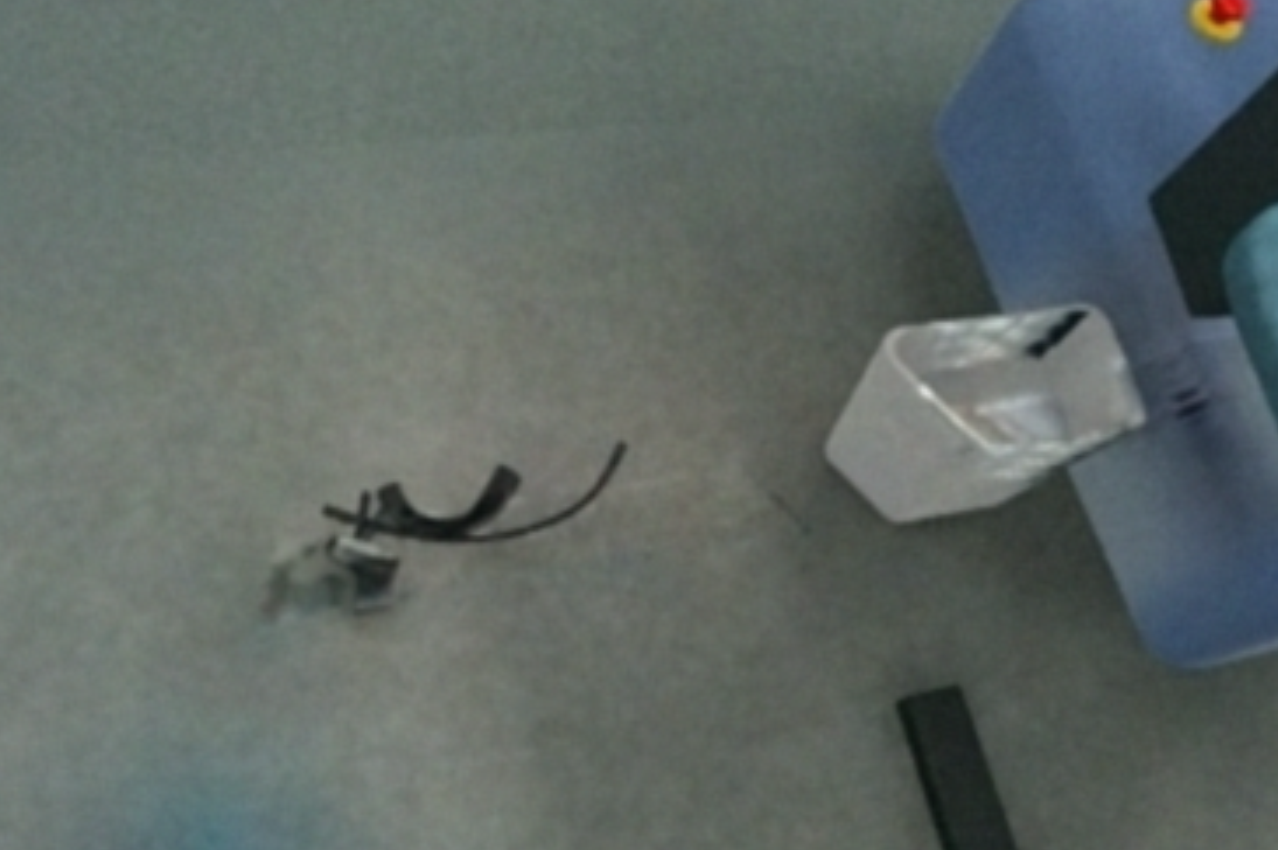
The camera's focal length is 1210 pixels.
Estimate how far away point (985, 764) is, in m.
1.26
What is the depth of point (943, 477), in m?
1.25
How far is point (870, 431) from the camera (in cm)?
129.6
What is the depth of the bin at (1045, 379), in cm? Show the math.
Physical size: about 32.3 cm
Opposite edges: (830, 437), (1134, 382)
Apparent size = sqrt((1134 - 830)^2 + (437 - 382)^2) = 309 px
Distance = focal length * physical size / apparent size = 1210 * 32.3 / 309 = 126.5 cm
